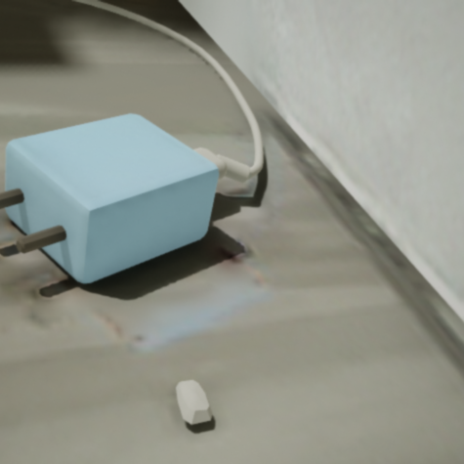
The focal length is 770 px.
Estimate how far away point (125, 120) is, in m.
0.216
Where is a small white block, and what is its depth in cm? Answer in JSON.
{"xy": [190, 410], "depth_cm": 16.2}
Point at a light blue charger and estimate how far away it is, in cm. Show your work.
Position in the image: (140, 198)
Edges: (7, 143), (189, 243)
Size in the image = sqrt((189 - 7)^2 + (243 - 143)^2) = 208 px
Actual size: about 5.5 cm
Depth = focal length * actual size / size in the image = 770 * 5.5 / 208 = 20.4 cm
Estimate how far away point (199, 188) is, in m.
0.202
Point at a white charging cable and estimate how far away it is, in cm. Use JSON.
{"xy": [232, 168], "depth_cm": 23.0}
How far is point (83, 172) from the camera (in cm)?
19.1
